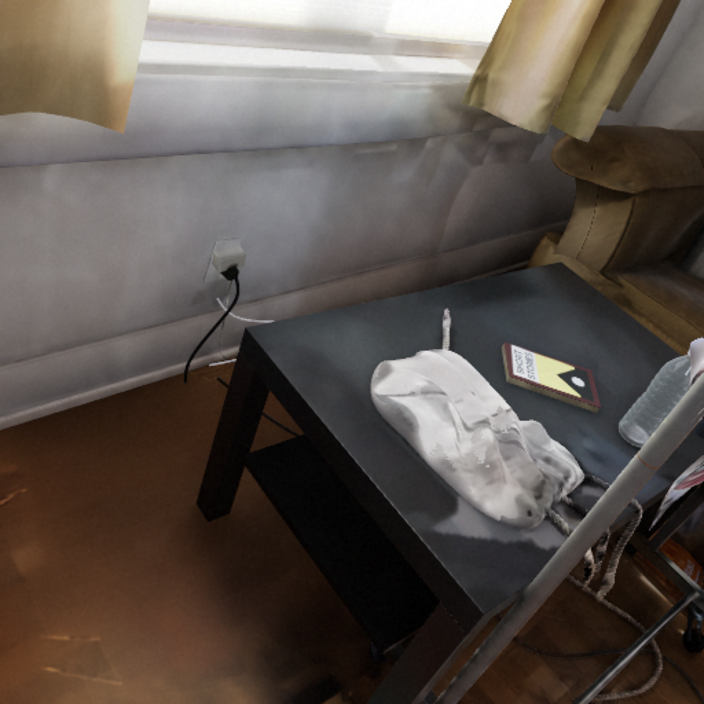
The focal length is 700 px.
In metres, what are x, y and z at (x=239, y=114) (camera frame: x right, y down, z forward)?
(-0.192, -0.407, 1.195)

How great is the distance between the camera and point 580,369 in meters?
1.304

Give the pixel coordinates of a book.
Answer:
(528, 369)

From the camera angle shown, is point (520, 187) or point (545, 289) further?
point (520, 187)

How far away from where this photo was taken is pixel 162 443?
146.4 cm

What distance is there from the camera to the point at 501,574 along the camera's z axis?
888mm

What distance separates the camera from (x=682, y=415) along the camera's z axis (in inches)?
27.28

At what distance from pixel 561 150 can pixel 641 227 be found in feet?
0.888

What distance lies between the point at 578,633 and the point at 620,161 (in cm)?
105.2

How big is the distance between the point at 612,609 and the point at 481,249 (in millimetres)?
1240

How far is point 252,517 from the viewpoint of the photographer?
1.392 m

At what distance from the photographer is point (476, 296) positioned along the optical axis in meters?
1.421

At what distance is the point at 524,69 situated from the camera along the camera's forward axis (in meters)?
1.430

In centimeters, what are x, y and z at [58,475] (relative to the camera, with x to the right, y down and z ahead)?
(-55.9, 23.4, 132.7)

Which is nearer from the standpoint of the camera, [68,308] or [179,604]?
[179,604]

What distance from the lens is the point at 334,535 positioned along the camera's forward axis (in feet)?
3.748

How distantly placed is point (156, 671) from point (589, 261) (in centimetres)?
133.1

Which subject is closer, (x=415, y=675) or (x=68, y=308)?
(x=415, y=675)

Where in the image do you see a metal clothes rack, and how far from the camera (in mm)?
[682, 411], 692 mm
